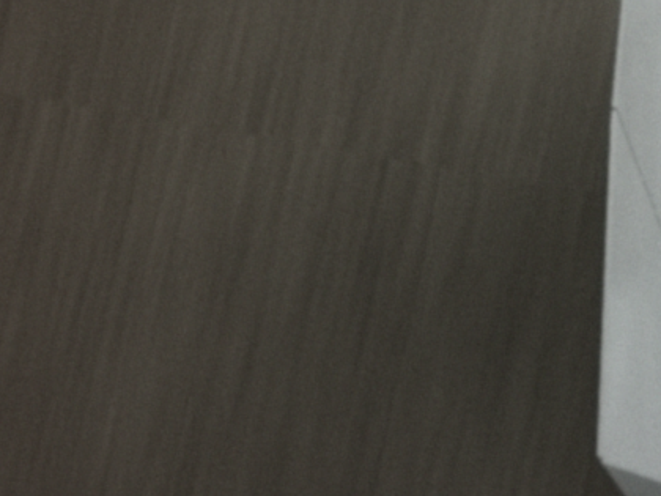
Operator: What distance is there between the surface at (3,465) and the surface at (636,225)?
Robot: 6.2 feet
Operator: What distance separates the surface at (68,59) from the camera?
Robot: 18.5 feet
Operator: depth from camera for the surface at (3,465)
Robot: 18.1 feet
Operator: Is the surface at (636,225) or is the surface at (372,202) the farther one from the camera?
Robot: the surface at (372,202)
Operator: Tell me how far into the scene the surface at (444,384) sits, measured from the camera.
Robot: 17.7 feet
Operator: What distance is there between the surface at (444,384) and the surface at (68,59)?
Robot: 2.9 feet
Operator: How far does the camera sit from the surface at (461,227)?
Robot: 17.9 feet
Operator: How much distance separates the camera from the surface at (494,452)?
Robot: 17.6 feet
